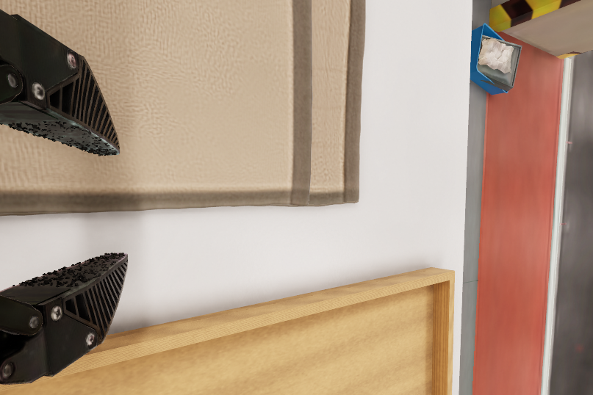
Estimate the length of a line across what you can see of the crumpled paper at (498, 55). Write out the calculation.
True span ≈ 14.2 cm
Endpoints: (480, 51), (511, 58)
Span in pixels = sqrt((511 - 480)^2 + (58 - 51)^2) = 32 px
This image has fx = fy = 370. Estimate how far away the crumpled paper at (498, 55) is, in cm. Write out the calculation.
Distance from the camera = focal length * true span / span in pixels = 370 * 14.2 / 32 = 164.2 cm
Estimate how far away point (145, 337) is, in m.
0.214
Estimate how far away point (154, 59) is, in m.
0.216
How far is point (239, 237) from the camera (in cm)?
26.1
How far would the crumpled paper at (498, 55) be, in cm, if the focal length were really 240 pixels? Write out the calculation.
Distance from the camera = focal length * true span / span in pixels = 240 * 14.2 / 32 = 106.5 cm
